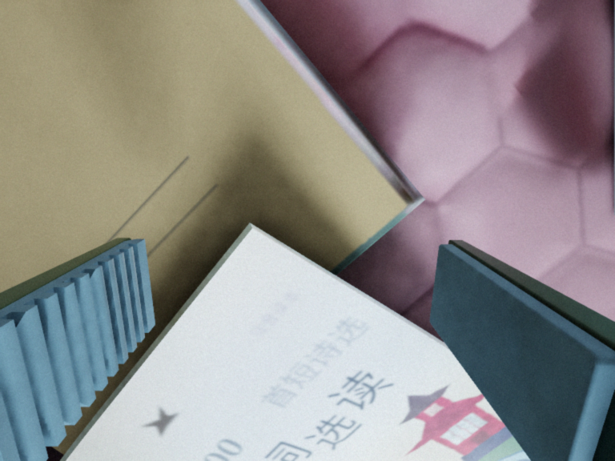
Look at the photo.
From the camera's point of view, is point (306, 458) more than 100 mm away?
yes
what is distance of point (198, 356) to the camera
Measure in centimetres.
about 11.5 cm
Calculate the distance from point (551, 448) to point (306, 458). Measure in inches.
about 5.4 in
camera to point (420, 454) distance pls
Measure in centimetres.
about 16.9 cm
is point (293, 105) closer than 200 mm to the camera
yes
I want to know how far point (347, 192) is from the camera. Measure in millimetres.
about 116 mm
